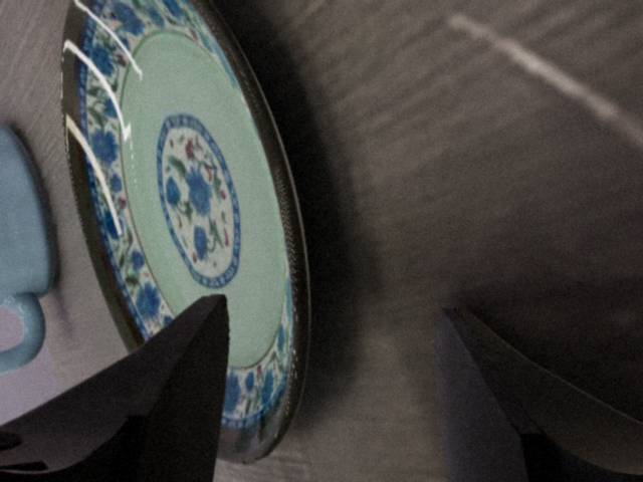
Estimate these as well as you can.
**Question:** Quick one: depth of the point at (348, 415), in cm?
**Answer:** about 19.9 cm

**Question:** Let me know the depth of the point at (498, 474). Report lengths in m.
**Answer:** about 0.099 m

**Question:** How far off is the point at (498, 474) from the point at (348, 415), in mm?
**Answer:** about 103 mm

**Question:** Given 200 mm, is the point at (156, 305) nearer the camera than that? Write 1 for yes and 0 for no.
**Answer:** 0

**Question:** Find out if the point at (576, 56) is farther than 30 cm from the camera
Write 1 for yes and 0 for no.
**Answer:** 0

